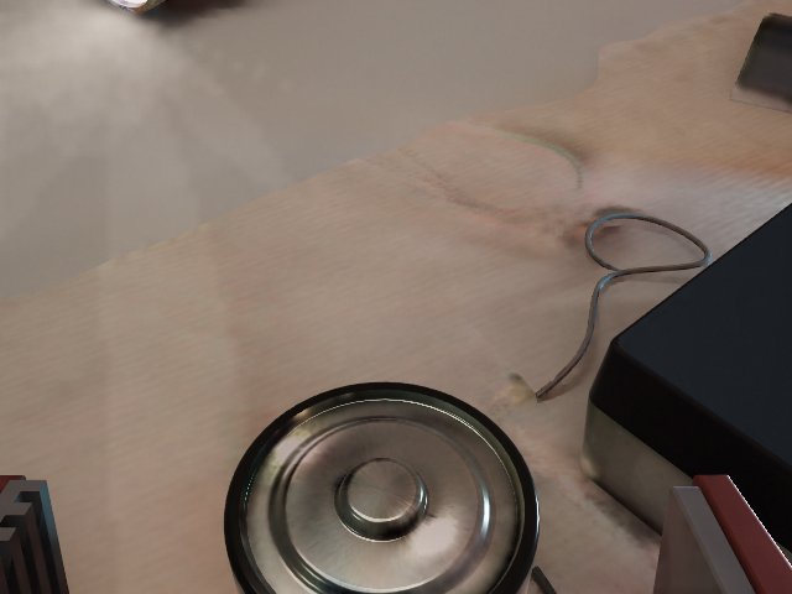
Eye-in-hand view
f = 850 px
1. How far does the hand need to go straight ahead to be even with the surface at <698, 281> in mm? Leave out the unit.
53
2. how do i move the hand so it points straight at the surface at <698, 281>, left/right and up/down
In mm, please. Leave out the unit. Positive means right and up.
[+55, +11]
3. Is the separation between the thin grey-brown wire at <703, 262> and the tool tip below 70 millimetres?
no
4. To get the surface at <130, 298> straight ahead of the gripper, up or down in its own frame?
down
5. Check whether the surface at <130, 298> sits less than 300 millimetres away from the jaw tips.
yes
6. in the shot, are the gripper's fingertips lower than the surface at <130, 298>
yes
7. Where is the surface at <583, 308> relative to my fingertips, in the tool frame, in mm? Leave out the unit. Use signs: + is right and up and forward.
[+45, -12, +91]
